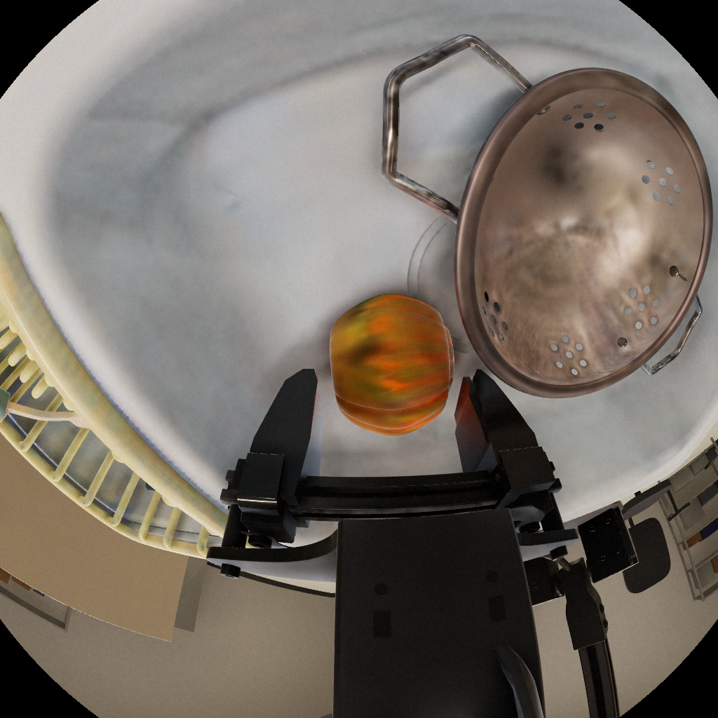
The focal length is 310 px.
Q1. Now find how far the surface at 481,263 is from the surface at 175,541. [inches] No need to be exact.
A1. ~8 inches

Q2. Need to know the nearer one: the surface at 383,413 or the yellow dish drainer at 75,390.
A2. The yellow dish drainer at 75,390 is the nearer one.

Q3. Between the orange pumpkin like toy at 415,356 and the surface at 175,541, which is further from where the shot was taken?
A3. I'd go with the surface at 175,541.

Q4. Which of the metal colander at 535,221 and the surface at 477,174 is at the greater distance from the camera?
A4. The metal colander at 535,221, it's more distant.

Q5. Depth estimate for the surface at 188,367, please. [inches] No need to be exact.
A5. 3 inches.

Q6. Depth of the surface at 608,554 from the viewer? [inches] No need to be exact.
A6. The surface at 608,554 sits about 5 inches away.

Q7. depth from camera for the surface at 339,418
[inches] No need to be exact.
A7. Roughly 6 inches.

